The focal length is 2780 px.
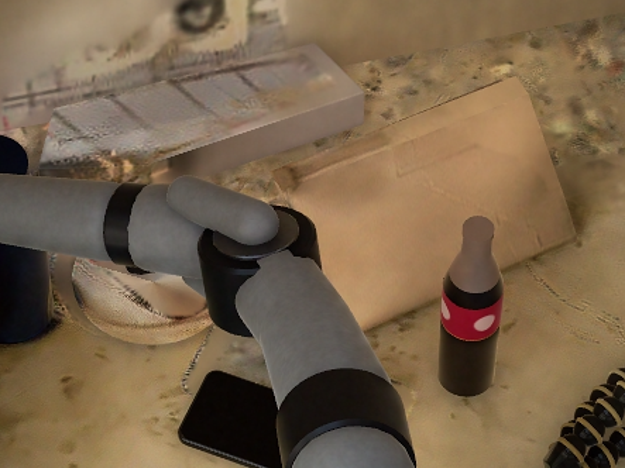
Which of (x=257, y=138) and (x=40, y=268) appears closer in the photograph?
(x=40, y=268)

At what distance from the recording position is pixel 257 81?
8.361 ft

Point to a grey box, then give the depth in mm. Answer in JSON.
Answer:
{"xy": [247, 114], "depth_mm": 2525}

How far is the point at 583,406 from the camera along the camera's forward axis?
2.369 m

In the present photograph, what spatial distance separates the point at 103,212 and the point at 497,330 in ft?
1.349

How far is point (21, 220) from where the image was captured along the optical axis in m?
2.119

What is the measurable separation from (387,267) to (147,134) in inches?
10.38

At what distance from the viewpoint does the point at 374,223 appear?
237.8 centimetres

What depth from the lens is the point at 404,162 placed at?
7.722ft

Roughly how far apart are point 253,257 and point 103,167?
521 mm

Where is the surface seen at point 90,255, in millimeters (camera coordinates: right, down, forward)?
(-168, 17, 2112)

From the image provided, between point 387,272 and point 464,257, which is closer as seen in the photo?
point 464,257

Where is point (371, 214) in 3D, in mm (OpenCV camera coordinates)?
(50, -16, 2371)

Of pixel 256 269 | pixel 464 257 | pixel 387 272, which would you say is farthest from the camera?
pixel 387 272

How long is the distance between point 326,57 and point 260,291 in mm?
625

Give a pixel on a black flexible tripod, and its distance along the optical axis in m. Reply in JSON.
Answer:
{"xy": [581, 467], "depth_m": 2.334}

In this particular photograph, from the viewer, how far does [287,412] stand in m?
1.856

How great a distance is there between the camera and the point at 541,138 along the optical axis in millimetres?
2410

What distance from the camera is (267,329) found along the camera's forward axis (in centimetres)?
194.9
